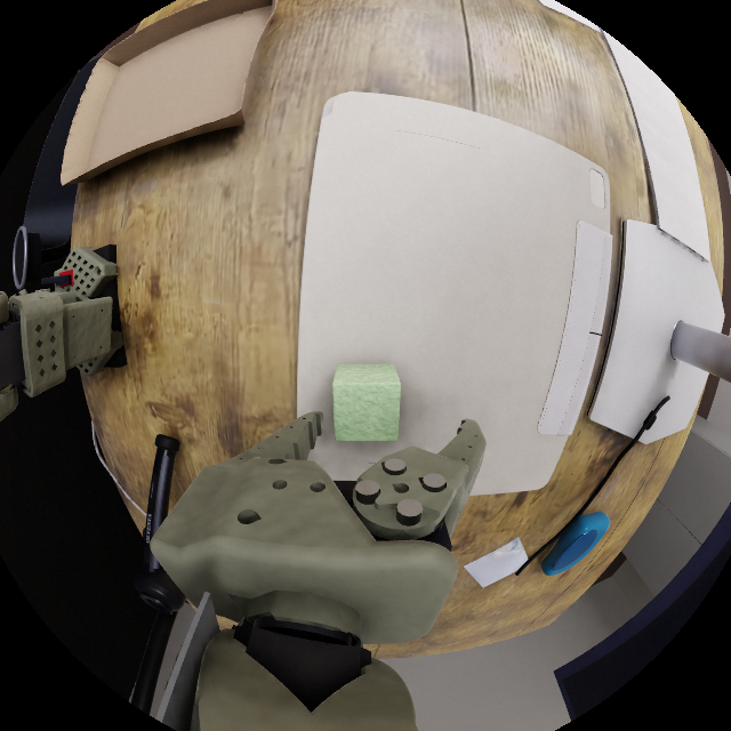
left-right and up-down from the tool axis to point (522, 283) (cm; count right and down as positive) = (10.4, -6.8)
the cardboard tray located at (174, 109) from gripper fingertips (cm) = 26.5
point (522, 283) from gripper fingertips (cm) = 13.0
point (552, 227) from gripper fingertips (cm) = 17.2
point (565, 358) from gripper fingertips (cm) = 15.5
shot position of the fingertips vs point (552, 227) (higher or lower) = lower
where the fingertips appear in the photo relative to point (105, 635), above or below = above
